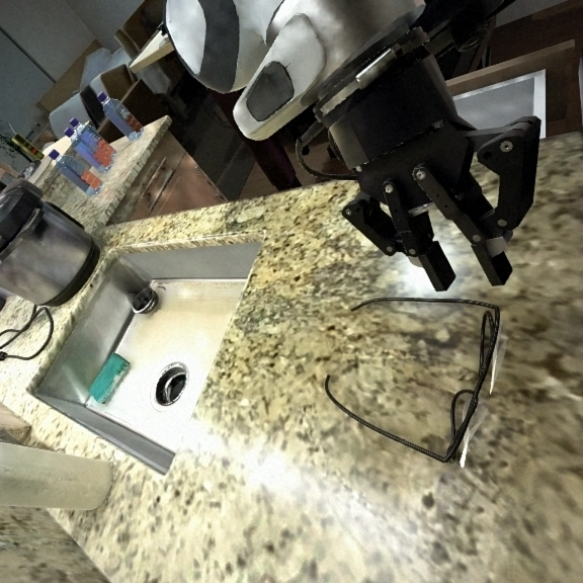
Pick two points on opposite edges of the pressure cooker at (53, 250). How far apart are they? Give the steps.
Actual size ≈ 25.0 cm
Endpoints: (9, 291), (82, 224)
Size in the image = √((82 − 9)² + (291 − 224)²) = 99 px
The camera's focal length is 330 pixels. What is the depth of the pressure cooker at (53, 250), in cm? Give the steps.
Depth = focal length × actual size ÷ size in the image = 330 × 25.0 ÷ 99 = 83.3 cm
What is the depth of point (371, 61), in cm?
18.7
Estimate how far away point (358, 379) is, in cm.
35.0
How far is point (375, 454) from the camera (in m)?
0.306
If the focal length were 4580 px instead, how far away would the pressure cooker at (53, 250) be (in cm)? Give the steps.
Depth = focal length × actual size ÷ size in the image = 4580 × 25.0 ÷ 99 = 1156.6 cm
